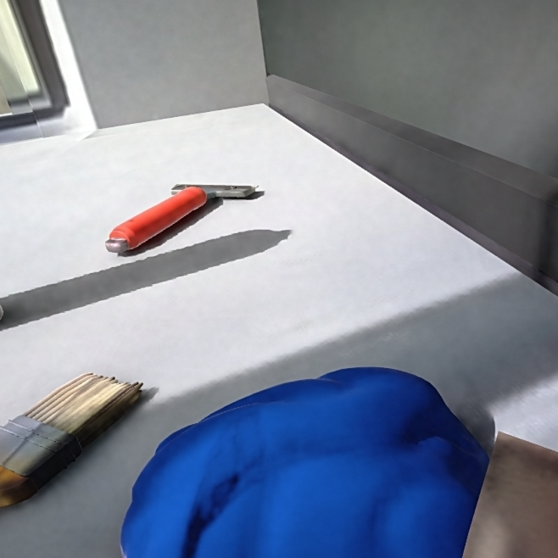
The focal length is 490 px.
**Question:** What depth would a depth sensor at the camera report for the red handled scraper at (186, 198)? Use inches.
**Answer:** ~20.0 inches

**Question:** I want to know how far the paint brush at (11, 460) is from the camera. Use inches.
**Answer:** ~8.4 inches

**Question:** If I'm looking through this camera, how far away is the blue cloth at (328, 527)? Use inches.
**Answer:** ~5.3 inches

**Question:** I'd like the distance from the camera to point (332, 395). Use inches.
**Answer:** ~6.5 inches

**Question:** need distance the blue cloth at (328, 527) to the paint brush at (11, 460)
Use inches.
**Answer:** ~6.0 inches

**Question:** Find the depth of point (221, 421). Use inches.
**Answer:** ~6.3 inches

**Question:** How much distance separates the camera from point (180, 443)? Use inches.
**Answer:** ~6.3 inches

